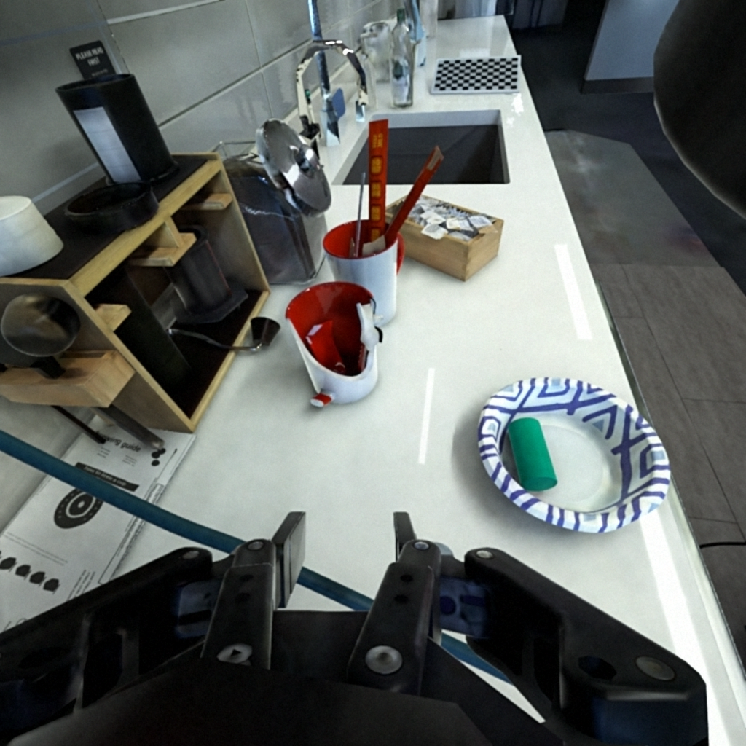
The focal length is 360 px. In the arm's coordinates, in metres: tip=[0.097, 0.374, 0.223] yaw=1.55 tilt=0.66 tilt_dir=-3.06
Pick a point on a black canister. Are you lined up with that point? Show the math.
Black canister: pixel (130, 152)
Where the gripper would land if lowered straight down: (375, 601)
Gap right in the image ≈ -0.218 m
Gap up in the image ≈ 0.338 m
Image right, in the arm's axes = (cos(yaw), sin(yaw)) = (cos(1.55), sin(1.55)) = (0.021, 1.000)
Image up, in the arm's axes = (-sin(yaw), cos(yaw)) = (-1.000, 0.021)
Move = gap right * image right + gap up * image up = -0.218 * (0.021, 1.000) + 0.338 * (-1.000, 0.021) = (-0.343, -0.211) m
Goal = tip + move = (0.097, 0.374) + (-0.343, -0.211) = (-0.246, 0.163) m
Distance to move = sqrt((-0.343)^2 + (-0.211)^2) = 0.403 m
Lined up (within 0.02 m)? 0.403 >= 0.02, so no
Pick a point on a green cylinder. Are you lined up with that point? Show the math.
Green cylinder: pixel (527, 440)
Where the gripper would land if lowered straight down: (375, 601)
Gap right in the image ≈ 0.142 m
Gap up in the image ≈ 0.119 m
Image right, in the arm's axes = (cos(yaw), sin(yaw)) = (cos(1.55), sin(1.55)) = (0.021, 1.000)
Image up, in the arm's axes = (-sin(yaw), cos(yaw)) = (-1.000, 0.021)
Move = gap right * image right + gap up * image up = 0.142 * (0.021, 1.000) + 0.119 * (-1.000, 0.021) = (-0.116, 0.144) m
Goal = tip + move = (0.097, 0.374) + (-0.116, 0.144) = (-0.019, 0.518) m
Distance to move = sqrt((-0.116)^2 + 0.144^2) = 0.185 m
Lined up (within 0.02 m)? 0.185 >= 0.02, so no
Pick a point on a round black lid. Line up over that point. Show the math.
Round black lid: pixel (121, 199)
Where the gripper would land if lowered straight down: (375, 601)
Gap right in the image ≈ -0.228 m
Gap up in the image ≈ 0.302 m
Image right, in the arm's axes = (cos(yaw), sin(yaw)) = (cos(1.55), sin(1.55)) = (0.021, 1.000)
Image up, in the arm's axes = (-sin(yaw), cos(yaw)) = (-1.000, 0.021)
Move = gap right * image right + gap up * image up = -0.228 * (0.021, 1.000) + 0.302 * (-1.000, 0.021) = (-0.307, -0.222) m
Goal = tip + move = (0.097, 0.374) + (-0.307, -0.222) = (-0.210, 0.152) m
Distance to move = sqrt((-0.307)^2 + (-0.222)^2) = 0.379 m
Lined up before moving (within 0.02 m)? 0.379 >= 0.02, so no
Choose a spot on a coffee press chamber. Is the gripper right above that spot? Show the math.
Coffee press chamber: pixel (206, 307)
Where the gripper would land if lowered straight down: (375, 601)
Gap right in the image ≈ -0.218 m
Gap up in the image ≈ 0.328 m
Image right, in the arm's axes = (cos(yaw), sin(yaw)) = (cos(1.55), sin(1.55)) = (0.021, 1.000)
Image up, in the arm's axes = (-sin(yaw), cos(yaw)) = (-1.000, 0.021)
Move = gap right * image right + gap up * image up = -0.218 * (0.021, 1.000) + 0.328 * (-1.000, 0.021) = (-0.333, -0.211) m
Goal = tip + move = (0.097, 0.374) + (-0.333, -0.211) = (-0.236, 0.163) m
Distance to move = sqrt((-0.333)^2 + (-0.211)^2) = 0.394 m
Lined up (within 0.02 m)? 0.394 >= 0.02, so no
